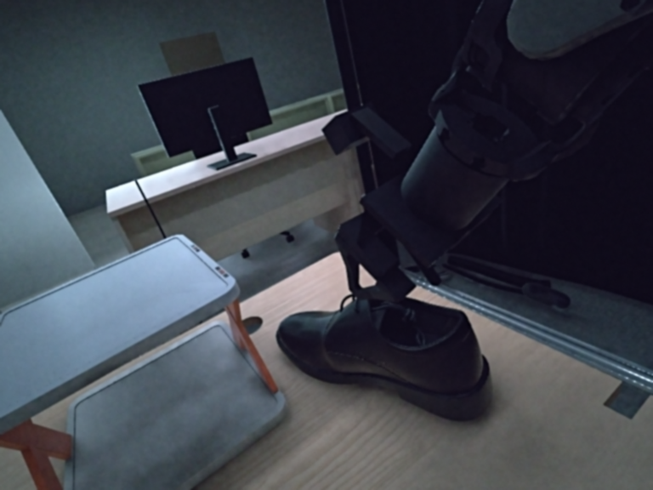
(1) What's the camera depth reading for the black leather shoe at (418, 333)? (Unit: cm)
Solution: 39.0 cm
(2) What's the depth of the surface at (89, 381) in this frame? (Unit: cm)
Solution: 29.5 cm
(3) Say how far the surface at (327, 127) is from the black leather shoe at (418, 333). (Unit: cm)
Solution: 23.8 cm
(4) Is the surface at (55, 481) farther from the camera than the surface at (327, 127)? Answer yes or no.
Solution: yes
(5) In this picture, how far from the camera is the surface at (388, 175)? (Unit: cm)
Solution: 174.8 cm
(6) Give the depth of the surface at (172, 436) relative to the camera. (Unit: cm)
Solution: 42.3 cm
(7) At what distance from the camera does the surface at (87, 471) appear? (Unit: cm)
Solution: 40.9 cm
